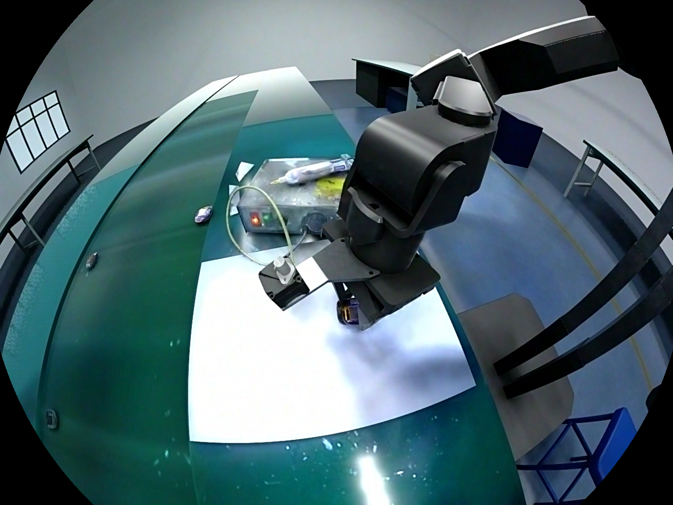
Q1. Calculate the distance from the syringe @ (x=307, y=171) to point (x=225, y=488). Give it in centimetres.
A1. About 43.1 cm, straight-line.

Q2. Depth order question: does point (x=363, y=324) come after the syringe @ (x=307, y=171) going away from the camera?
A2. no

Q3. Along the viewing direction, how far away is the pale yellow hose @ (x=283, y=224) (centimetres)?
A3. Approximately 30.6 cm.

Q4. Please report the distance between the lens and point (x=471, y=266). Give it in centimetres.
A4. Maybe 123.4 cm.

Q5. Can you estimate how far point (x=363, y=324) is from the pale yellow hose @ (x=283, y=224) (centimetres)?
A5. Just about 16.4 cm.

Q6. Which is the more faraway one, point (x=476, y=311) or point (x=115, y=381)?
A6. The farther one is point (x=476, y=311).

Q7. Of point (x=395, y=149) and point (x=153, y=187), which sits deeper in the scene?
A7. Point (x=153, y=187) is the more distant one.

